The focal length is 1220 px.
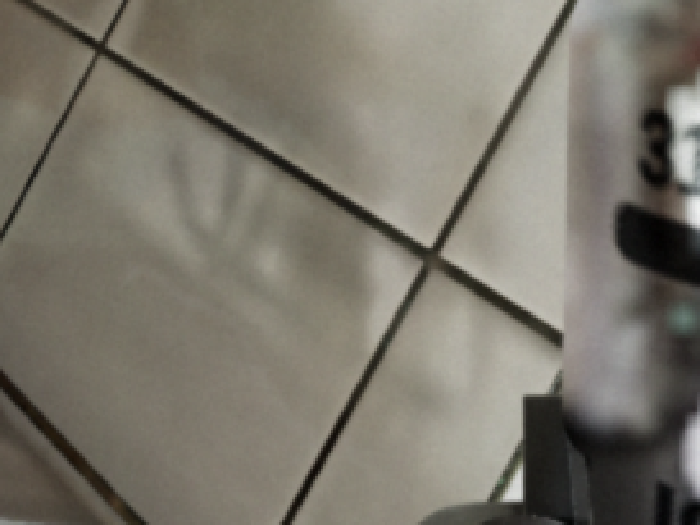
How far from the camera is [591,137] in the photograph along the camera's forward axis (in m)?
0.125

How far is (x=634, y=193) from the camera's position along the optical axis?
0.119 m

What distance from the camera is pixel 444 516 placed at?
13.5 cm

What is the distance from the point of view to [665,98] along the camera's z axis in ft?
0.368

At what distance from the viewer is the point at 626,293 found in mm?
124

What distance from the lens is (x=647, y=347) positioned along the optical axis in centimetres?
12.4

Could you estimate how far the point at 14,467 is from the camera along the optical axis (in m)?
0.218
